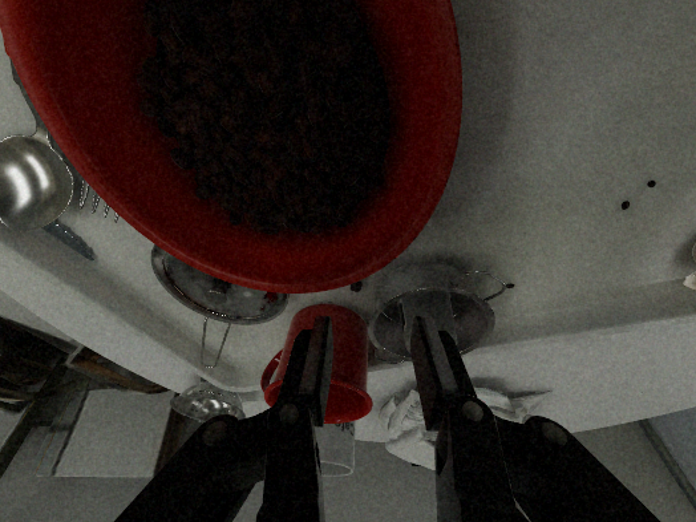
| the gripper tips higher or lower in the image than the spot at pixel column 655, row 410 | higher |
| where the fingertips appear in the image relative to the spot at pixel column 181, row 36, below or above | below |
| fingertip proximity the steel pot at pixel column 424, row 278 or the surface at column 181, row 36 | steel pot at pixel column 424, row 278 |
